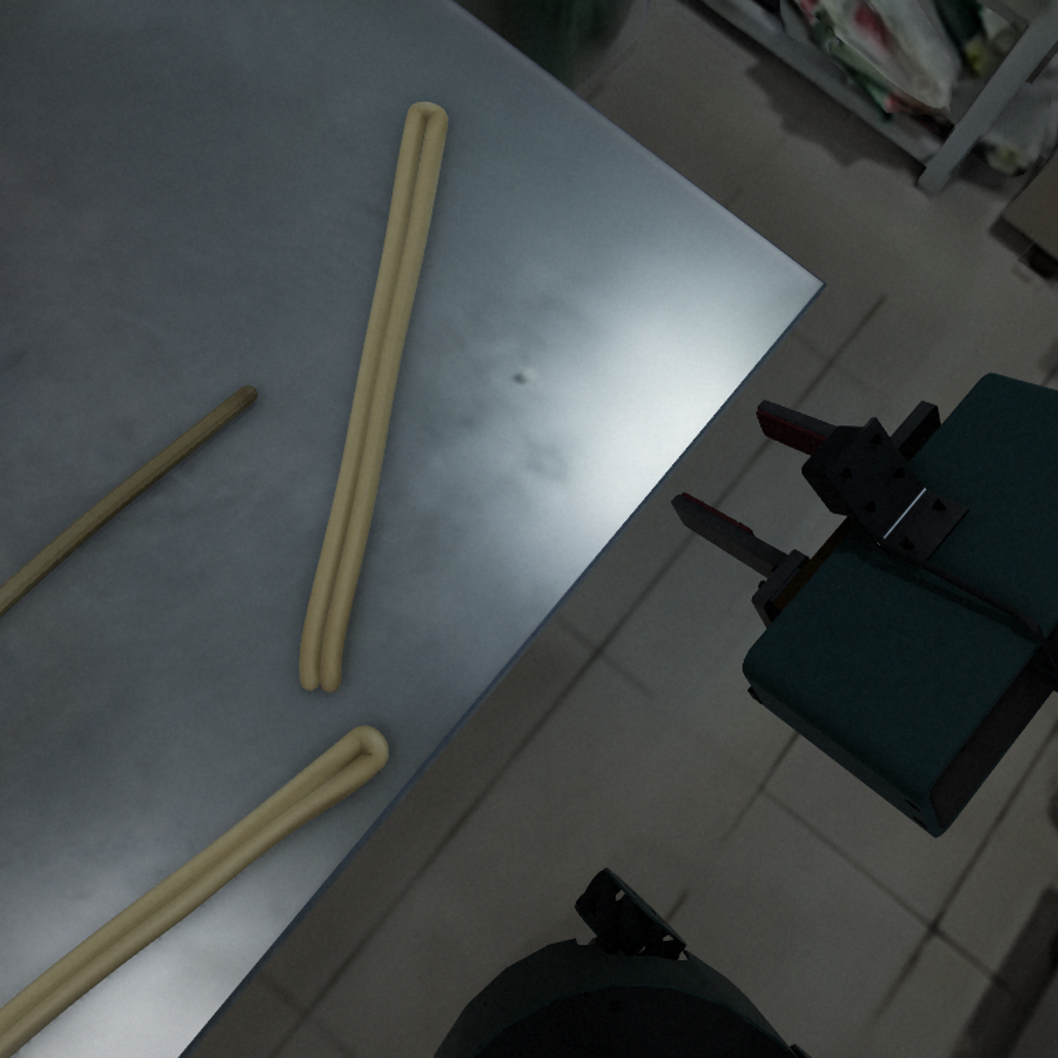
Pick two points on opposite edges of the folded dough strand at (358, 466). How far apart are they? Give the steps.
True size ~ 34.5 cm
Endpoints: (315, 688), (429, 102)
Apparent size = sqrt((429 - 315)**2 + (688 - 102)**2) = 597 px
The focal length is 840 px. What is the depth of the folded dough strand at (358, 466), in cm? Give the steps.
Depth = focal length * true size / apparent size = 840 * 34.5 / 597 = 48.5 cm
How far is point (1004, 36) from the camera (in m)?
1.169
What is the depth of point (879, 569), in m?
0.286
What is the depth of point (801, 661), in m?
0.279
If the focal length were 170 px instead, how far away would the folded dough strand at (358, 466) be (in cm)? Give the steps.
Depth = focal length * true size / apparent size = 170 * 34.5 / 597 = 9.8 cm
